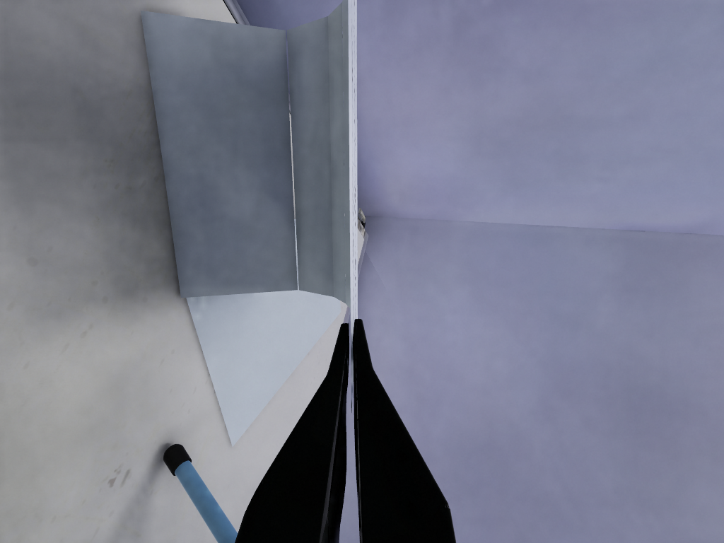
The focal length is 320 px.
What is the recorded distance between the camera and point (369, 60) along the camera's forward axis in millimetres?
380

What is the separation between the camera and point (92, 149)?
20.8cm

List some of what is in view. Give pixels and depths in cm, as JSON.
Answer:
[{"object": "light blue music stand", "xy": [194, 483], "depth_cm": 25.8}]

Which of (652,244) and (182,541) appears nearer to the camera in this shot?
(182,541)

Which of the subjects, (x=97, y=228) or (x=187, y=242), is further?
(x=187, y=242)

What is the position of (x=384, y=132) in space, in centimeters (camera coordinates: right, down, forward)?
(3.4, -20.7, 48.3)

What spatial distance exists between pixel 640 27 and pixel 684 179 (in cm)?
26.0

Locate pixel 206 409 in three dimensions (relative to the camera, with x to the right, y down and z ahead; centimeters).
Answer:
(-15.4, 13.7, 32.3)

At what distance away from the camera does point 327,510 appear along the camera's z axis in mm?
80

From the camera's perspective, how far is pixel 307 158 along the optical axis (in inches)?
10.45

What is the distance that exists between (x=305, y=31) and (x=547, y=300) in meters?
0.552

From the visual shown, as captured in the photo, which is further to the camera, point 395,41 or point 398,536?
point 395,41

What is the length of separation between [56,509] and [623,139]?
643 millimetres

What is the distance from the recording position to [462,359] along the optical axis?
1.909ft

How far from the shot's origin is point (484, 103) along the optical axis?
400mm

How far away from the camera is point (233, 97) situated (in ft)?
0.832

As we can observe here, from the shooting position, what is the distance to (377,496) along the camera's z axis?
0.082 metres

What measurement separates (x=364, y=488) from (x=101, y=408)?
0.783 ft
